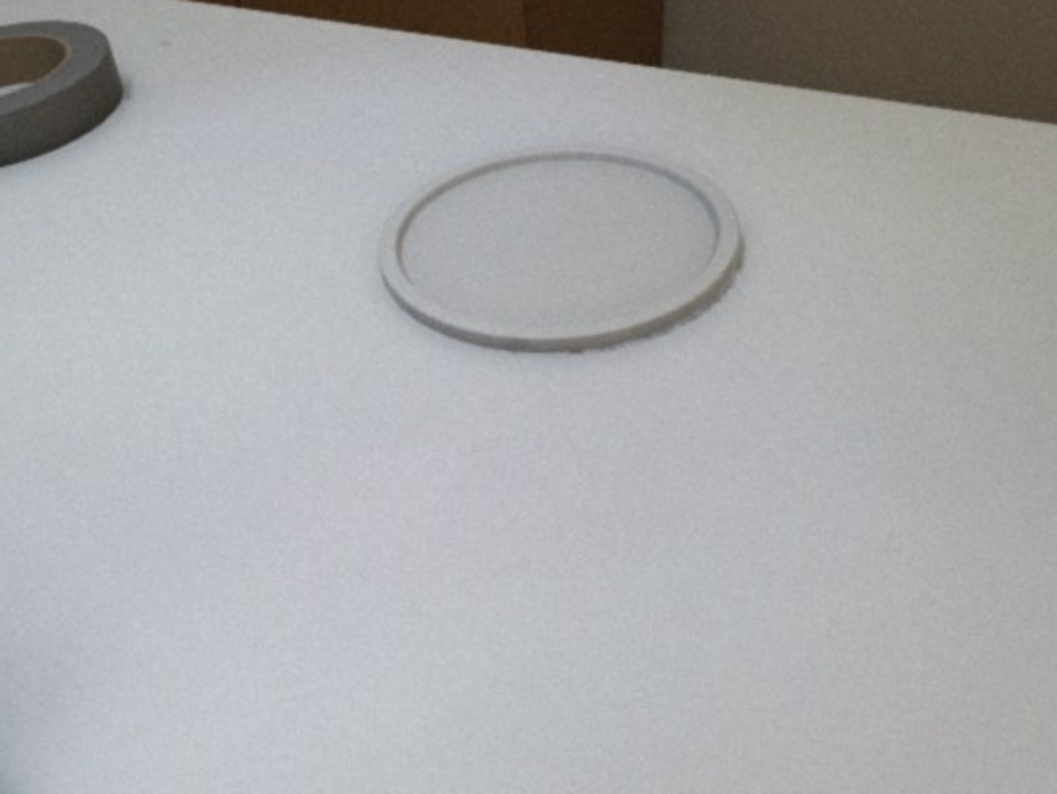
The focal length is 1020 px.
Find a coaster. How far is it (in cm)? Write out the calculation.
Pixel: (470, 275)
Opposite edges: (379, 247), (738, 247)
Size in the image = 738 − 379 = 359 px
Physical size ≈ 9.8 cm
Distance = focal length × physical size / size in the image = 1020 × 9.8 / 359 = 27.8 cm
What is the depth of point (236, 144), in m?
0.359
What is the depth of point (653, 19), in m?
1.543
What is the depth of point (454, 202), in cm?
30.7
